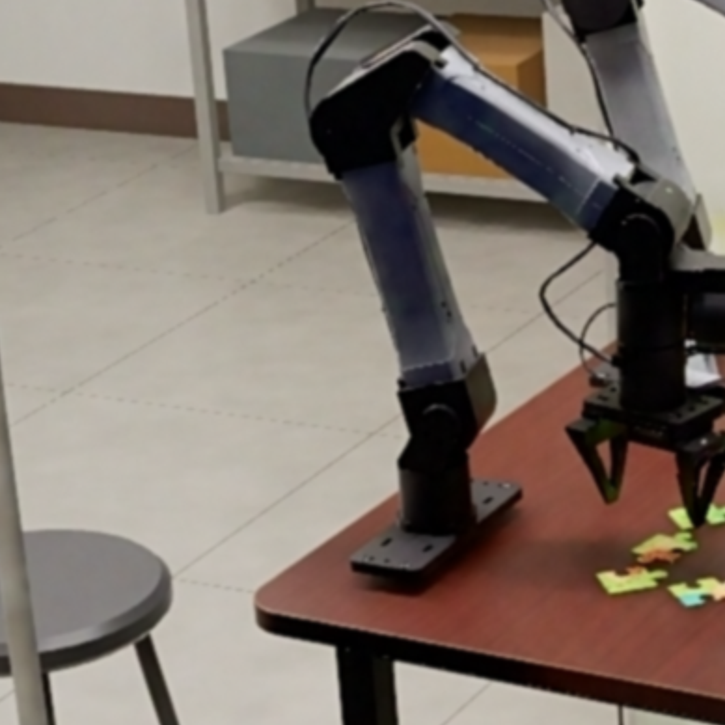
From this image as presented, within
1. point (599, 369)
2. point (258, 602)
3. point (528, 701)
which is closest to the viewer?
point (258, 602)

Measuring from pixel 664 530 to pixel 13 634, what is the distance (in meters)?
0.56

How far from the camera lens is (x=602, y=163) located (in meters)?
2.53

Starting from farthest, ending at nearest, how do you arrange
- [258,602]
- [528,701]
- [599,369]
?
1. [528,701]
2. [599,369]
3. [258,602]

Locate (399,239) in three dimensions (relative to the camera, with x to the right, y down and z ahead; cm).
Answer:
(3.1, -10.1, 259.7)

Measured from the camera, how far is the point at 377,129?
2.54 metres

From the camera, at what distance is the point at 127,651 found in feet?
14.24

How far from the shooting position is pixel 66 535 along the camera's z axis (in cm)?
352.6

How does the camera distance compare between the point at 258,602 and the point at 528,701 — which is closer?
the point at 258,602

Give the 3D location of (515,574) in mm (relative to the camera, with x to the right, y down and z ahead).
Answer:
(129, 179, 2641)

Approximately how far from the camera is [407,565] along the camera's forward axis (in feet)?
8.58

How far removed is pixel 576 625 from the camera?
253.7 centimetres

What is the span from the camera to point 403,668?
4.22 metres

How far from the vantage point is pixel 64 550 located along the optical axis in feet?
11.44

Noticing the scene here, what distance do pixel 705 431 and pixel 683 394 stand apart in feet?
0.12

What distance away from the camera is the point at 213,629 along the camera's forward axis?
172.73 inches

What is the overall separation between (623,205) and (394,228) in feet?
0.65

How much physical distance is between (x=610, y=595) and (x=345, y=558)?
249 millimetres

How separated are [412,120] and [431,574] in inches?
15.09

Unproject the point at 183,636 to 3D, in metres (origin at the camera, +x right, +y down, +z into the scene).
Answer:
(-0.250, 0.382, 4.372)

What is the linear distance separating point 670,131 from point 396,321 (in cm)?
48.4

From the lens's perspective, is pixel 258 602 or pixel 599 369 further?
pixel 599 369
